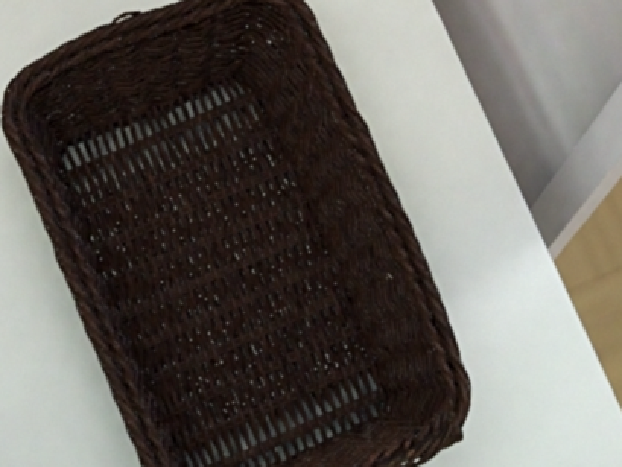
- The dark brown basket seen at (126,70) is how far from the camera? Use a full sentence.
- Looking through the camera, the dark brown basket seen at (126,70) is about 2.09 metres away.
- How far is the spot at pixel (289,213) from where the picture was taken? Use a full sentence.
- The photo places the spot at pixel (289,213) at a depth of 2.14 metres.
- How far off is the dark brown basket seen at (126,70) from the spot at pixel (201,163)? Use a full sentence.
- The distance separating the spot at pixel (201,163) and the dark brown basket seen at (126,70) is roughly 0.08 metres.
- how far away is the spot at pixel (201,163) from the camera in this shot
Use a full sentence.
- In camera coordinates, the spot at pixel (201,163) has a depth of 2.14 metres.
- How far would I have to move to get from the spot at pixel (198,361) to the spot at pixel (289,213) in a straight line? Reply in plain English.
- Straight-line distance, the spot at pixel (198,361) to the spot at pixel (289,213): 0.11 metres.
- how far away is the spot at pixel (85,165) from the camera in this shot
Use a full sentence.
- The spot at pixel (85,165) lies at roughly 2.13 metres from the camera.
